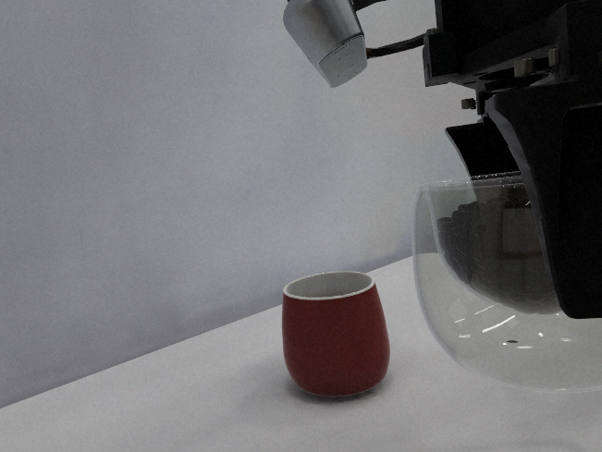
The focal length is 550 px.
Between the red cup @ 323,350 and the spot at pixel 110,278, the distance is 27.9 centimetres.
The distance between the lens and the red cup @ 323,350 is 45.0 centimetres.
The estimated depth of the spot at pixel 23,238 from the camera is 53.7 centimetres.
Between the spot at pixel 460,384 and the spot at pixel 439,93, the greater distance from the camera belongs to the spot at pixel 439,93.
